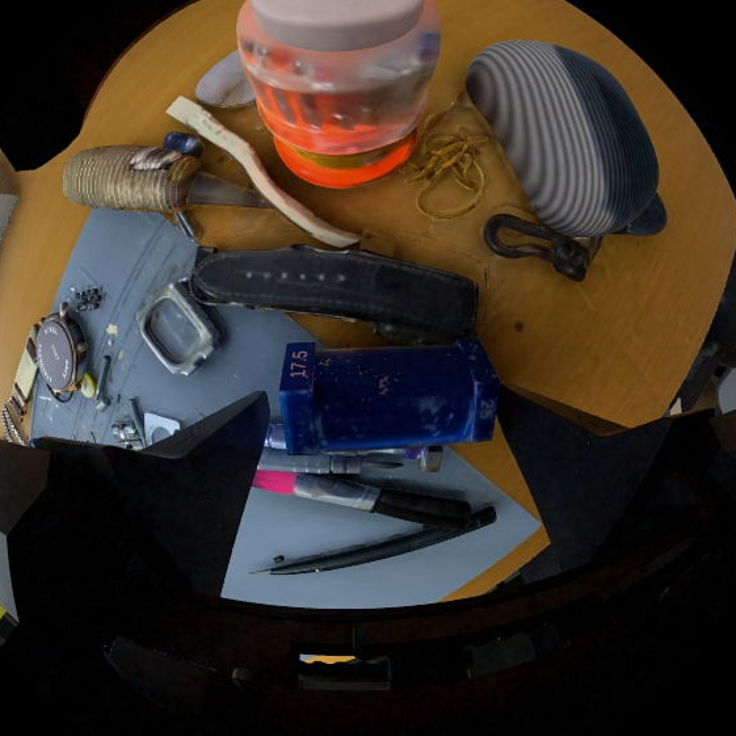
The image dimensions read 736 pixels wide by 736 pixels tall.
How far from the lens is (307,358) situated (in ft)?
0.323

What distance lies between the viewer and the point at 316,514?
14.9cm

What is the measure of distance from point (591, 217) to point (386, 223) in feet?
0.282

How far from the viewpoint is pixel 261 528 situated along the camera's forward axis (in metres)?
0.150

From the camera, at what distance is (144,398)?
4.97 inches

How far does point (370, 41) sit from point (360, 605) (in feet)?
0.897

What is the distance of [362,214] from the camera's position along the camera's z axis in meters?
0.113

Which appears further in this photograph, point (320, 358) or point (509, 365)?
point (509, 365)

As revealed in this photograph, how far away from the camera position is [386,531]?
15.5 cm

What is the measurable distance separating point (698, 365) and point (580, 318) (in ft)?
1.143

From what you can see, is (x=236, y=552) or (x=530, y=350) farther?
(x=236, y=552)

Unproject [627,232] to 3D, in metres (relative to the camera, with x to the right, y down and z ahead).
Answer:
(0.131, -0.068, 0.104)

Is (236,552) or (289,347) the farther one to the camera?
(236,552)

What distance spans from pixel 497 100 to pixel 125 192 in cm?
15.3

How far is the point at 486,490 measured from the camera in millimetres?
151

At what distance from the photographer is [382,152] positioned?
0.301ft

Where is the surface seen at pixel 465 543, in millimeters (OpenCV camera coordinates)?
(62, 108, 162)
